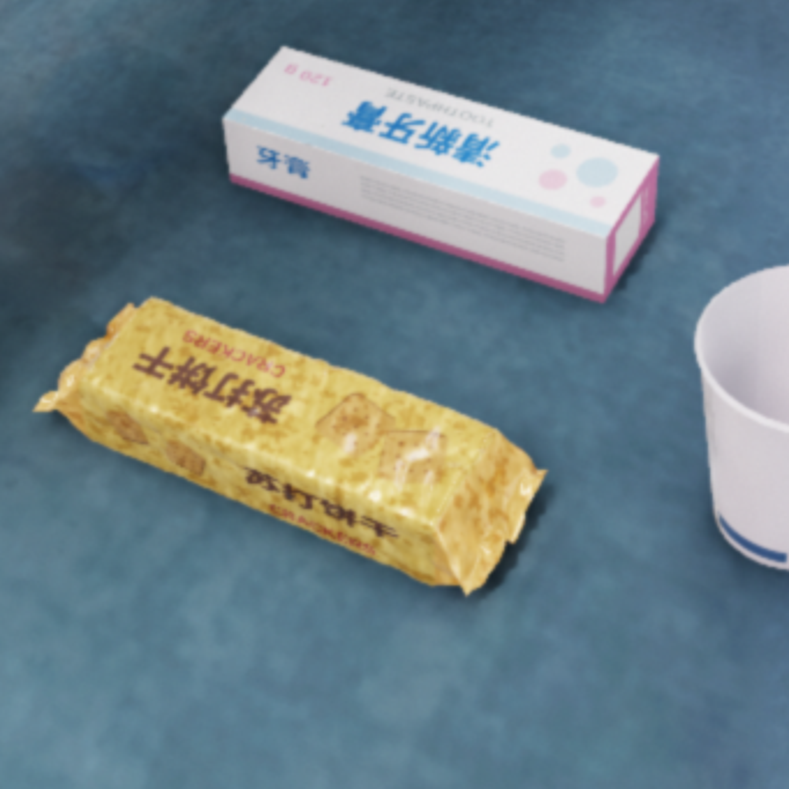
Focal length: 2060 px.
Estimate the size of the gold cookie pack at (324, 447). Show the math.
Physical span ≈ 19.7 cm
Edges: (88, 346), (520, 531)
Apparent span = √((520 − 88)² + (531 − 346)²) = 470 px
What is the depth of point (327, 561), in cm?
78.9
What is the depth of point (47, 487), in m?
0.832
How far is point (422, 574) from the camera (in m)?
0.772
